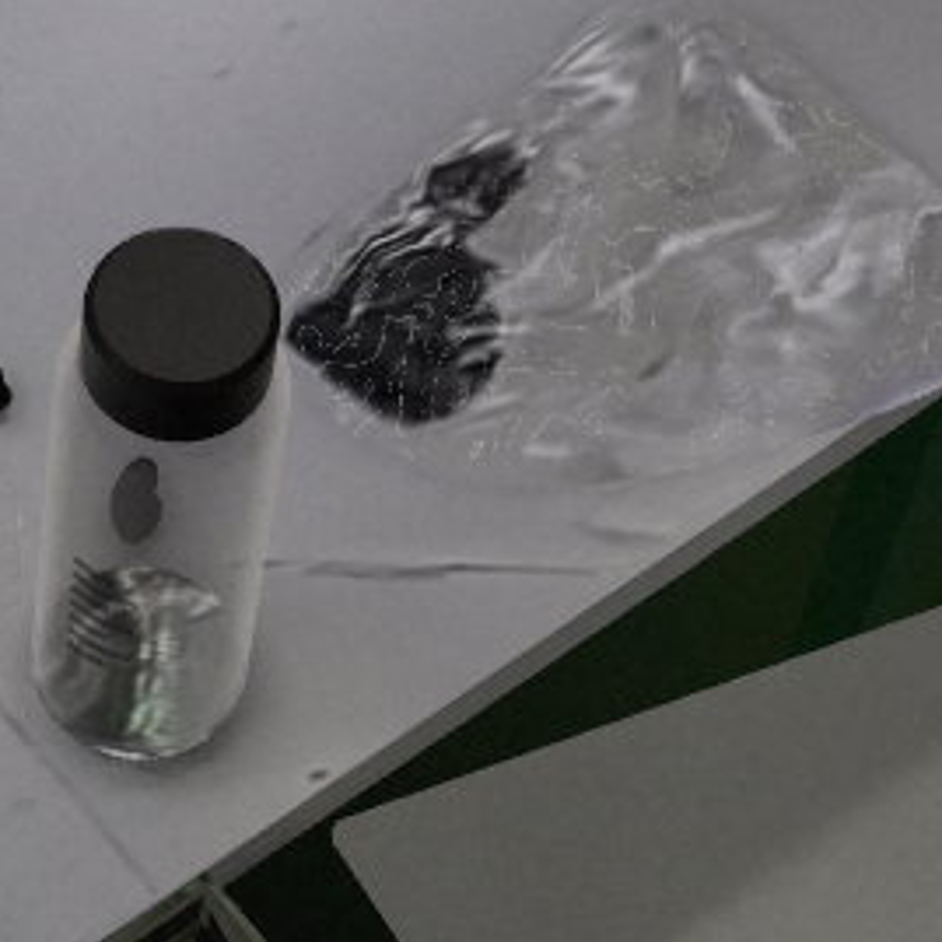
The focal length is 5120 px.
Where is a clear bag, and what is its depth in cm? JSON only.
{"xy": [642, 323], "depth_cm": 176.1}
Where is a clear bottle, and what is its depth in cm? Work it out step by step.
Location: (141, 583)
Edge pixels: (42, 532), (265, 555)
Span in the image = √((265 − 42)² + (555 − 532)²) = 224 px
Real span ≈ 6.9 cm
Distance = focal length × real span / span in the image = 5120 × 6.9 / 224 = 157.7 cm
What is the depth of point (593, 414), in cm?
174.8
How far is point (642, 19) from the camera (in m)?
1.837
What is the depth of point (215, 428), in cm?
149.7
